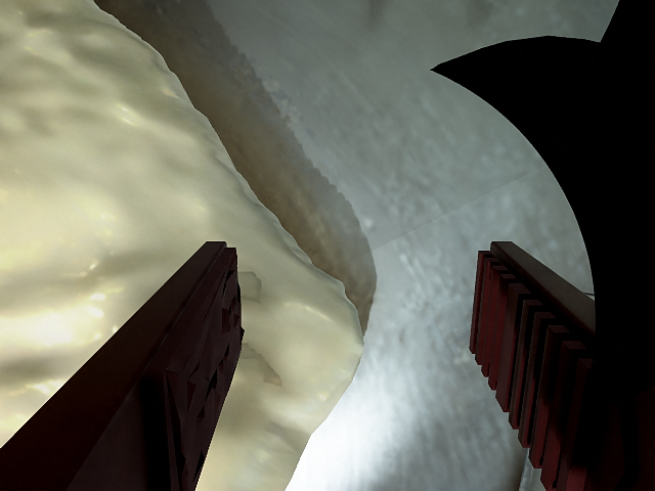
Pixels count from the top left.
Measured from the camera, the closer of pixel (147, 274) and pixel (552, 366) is pixel (552, 366).
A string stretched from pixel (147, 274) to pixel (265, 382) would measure 0.062 metres.
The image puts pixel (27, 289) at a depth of 0.188 metres.
